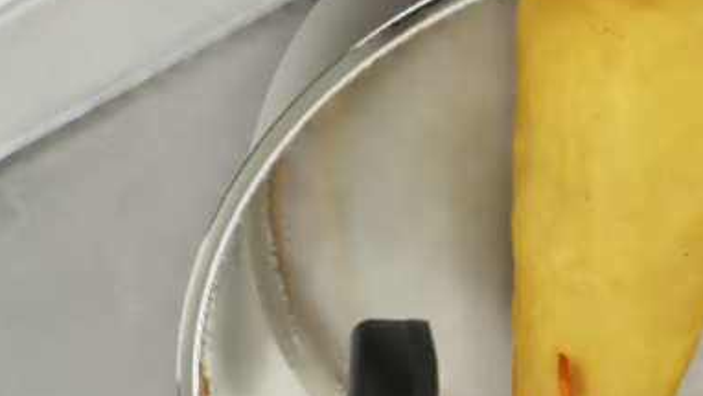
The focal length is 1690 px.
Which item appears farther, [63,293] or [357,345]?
[63,293]

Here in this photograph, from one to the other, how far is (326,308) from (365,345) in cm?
13.0

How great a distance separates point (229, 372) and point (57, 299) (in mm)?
57

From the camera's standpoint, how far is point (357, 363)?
0.15 m

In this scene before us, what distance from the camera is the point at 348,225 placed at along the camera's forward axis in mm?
278

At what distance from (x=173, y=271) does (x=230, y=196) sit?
0.261 ft

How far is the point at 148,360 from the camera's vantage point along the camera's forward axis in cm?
29.3

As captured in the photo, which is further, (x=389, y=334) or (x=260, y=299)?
(x=260, y=299)

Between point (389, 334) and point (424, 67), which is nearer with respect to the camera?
point (389, 334)

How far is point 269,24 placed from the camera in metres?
0.26

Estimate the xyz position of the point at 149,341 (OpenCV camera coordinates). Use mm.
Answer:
(-35, 25, 291)

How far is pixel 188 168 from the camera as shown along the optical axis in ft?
0.90

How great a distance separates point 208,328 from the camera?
22.2 cm

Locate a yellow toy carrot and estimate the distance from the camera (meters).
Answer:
[630, 225], 0.235 meters

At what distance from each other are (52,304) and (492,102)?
8.3 cm

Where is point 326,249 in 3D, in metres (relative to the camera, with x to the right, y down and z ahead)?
(-0.004, 0.009, 0.279)

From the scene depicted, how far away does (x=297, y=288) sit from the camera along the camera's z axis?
11.02 inches

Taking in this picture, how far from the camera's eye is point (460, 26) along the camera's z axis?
261 mm
